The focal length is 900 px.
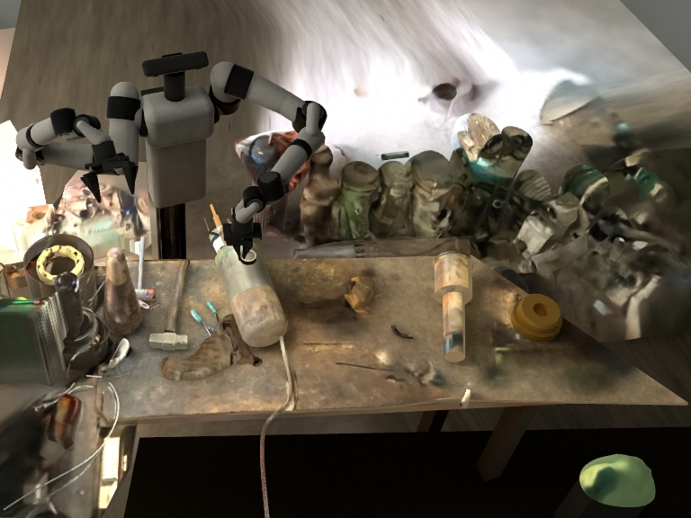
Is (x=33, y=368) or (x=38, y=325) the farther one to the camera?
(x=33, y=368)

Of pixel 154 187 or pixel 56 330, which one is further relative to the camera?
pixel 154 187

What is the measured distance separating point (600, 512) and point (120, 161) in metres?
1.729

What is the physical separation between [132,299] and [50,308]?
255mm

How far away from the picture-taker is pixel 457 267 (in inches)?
105.61

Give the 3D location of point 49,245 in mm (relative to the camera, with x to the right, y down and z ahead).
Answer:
(-834, -37, 2535)

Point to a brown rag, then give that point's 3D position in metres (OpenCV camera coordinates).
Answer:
[191,367], at (-0.422, 0.297, 2.466)

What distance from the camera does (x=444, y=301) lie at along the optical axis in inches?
104.67

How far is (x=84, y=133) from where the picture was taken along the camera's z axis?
2284 millimetres

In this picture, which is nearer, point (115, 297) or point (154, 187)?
point (115, 297)

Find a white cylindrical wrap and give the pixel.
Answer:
(213, 237)

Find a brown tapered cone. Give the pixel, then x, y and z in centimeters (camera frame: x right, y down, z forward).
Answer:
(126,317), at (-60.0, 16.1, 246.8)

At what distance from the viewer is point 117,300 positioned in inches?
94.84

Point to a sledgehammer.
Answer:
(175,340)

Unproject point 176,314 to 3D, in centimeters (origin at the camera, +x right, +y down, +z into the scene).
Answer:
(-47.9, 15.7, 255.9)

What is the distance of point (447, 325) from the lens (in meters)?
2.600

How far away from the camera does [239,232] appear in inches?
94.61

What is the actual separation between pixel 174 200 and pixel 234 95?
0.450 m

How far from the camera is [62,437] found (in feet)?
7.453

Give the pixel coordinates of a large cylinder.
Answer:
(257,294)

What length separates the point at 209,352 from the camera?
2.501 m

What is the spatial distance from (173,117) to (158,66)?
0.155 metres
